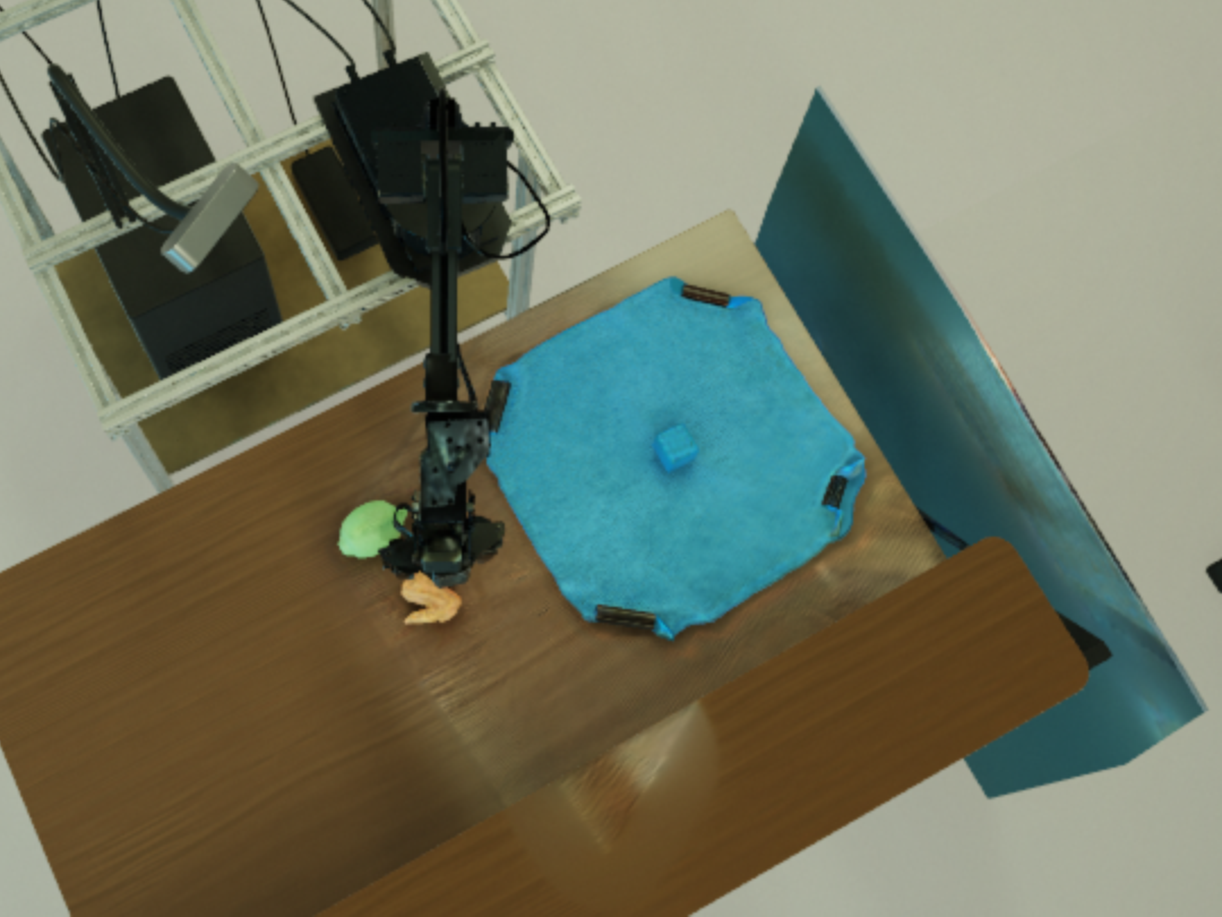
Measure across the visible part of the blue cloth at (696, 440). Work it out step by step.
Actual size ~ 29.0 cm
Opposite edges: (529, 541), (803, 376)
Apparent size = sqrt((803 - 529)**2 + (541 - 376)**2) = 320 px
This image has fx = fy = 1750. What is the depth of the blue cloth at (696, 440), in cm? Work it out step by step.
Depth = focal length * actual size / apparent size = 1750 * 29.0 / 320 = 158.6 cm
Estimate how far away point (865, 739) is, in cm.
134.7
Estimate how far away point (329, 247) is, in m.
2.21
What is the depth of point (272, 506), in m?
1.53
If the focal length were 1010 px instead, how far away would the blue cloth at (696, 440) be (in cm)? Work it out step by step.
Depth = focal length * actual size / apparent size = 1010 * 29.0 / 320 = 91.5 cm
